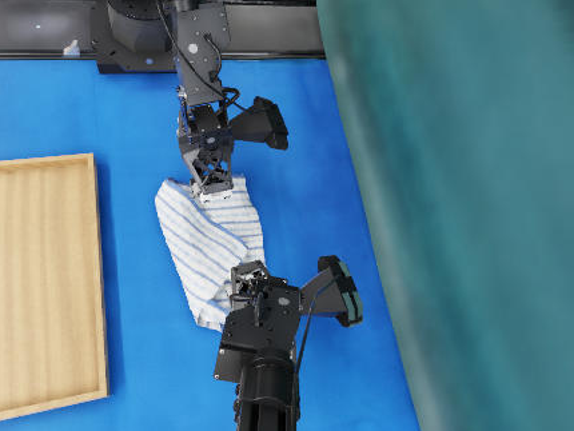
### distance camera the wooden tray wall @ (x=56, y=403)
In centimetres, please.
~56.4 cm

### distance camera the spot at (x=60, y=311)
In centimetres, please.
~62.5 cm

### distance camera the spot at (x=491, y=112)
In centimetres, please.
~51.4 cm

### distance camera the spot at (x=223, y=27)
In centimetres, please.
~51.3 cm

